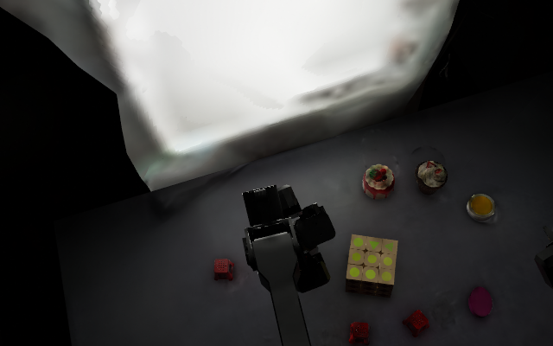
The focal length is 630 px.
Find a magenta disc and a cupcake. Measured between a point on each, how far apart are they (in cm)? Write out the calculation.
Magenta disc: at (479, 310), depth ≈ 118.7 cm
Cupcake: at (427, 185), depth ≈ 127.2 cm
Difference across the image ≈ 24.8 cm
Depth difference = 127.2 − 118.7 = 8.5 cm
Total distance = √(difference across the image² + depth difference²) = √(24.8² + 8.5²) = 26.2 cm
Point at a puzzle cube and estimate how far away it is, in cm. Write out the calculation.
Location: (379, 258)
Opposite edges: (367, 294), (375, 237)
Apparent span = √((375 − 367)² + (294 − 237)²) = 58 px
Actual span ≈ 11.7 cm
Depth = focal length × actual span / apparent span = 630 × 11.7 / 58 = 127.1 cm
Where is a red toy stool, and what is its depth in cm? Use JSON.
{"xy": [232, 264], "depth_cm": 126.8}
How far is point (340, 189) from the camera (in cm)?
133.9
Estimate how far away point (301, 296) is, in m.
1.241
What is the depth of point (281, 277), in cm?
90.7
